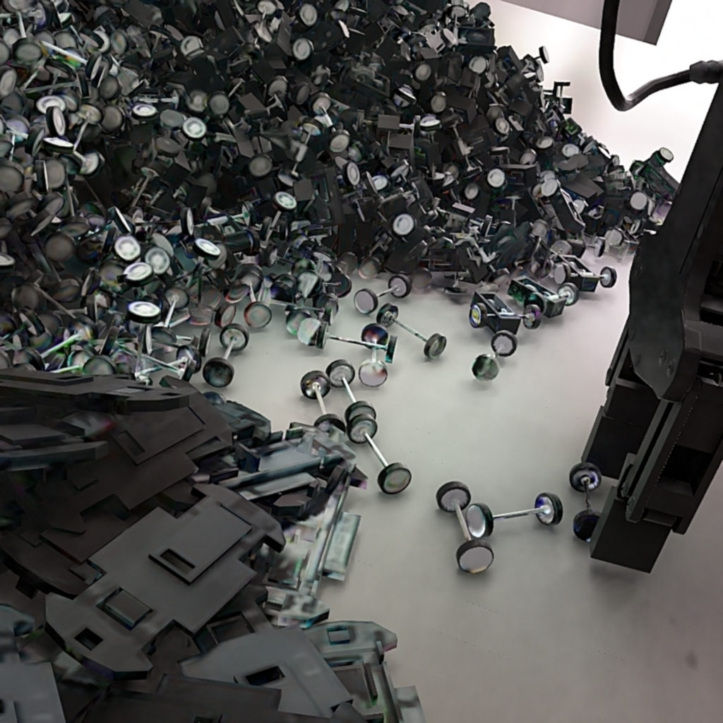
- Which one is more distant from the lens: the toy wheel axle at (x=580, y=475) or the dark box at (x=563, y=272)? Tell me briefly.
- Looks like the dark box.
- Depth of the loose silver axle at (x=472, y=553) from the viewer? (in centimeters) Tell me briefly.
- The camera is 26.8 centimeters from the loose silver axle at (x=472, y=553).
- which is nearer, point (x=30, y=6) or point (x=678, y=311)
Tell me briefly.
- Point (x=678, y=311), I think.
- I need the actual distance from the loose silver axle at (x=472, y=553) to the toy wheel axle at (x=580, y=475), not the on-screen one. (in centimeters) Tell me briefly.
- Approximately 6.6 centimeters.
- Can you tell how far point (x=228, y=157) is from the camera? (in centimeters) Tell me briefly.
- Approximately 42.0 centimeters.
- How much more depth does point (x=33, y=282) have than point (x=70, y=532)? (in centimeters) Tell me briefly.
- 9.2 centimeters.
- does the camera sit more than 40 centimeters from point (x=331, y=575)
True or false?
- False.
